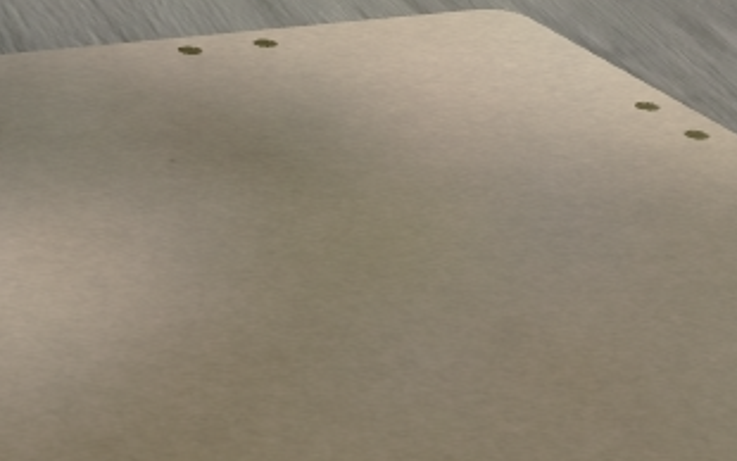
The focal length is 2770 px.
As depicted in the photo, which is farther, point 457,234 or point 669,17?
point 669,17

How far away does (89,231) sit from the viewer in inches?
12.93

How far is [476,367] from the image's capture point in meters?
0.301

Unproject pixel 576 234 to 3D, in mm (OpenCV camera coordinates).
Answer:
(26, 0, 340)

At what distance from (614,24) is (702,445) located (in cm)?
15.5

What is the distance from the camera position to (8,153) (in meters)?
0.351

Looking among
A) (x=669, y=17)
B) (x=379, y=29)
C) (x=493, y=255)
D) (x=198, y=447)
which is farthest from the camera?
(x=669, y=17)

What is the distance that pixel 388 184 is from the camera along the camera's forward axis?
13.82 inches

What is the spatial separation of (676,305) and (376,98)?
7.4 centimetres

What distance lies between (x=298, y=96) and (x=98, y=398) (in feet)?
0.331

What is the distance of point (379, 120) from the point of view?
373 millimetres

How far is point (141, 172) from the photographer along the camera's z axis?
1.142 ft

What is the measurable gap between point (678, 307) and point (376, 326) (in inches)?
1.46

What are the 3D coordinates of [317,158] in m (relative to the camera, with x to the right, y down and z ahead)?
(-0.007, -0.009, 0.358)

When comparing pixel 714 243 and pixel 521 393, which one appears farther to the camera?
pixel 714 243

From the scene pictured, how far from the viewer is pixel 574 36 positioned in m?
0.425

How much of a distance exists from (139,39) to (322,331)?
111mm

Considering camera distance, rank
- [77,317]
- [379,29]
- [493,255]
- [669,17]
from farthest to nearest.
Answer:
[669,17], [379,29], [493,255], [77,317]

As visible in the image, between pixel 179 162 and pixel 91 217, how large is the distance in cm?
2.3

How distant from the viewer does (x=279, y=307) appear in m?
0.312

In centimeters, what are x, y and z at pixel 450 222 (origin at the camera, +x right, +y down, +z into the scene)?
(1.0, -0.1, 34.1)

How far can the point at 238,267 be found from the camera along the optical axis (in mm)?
322
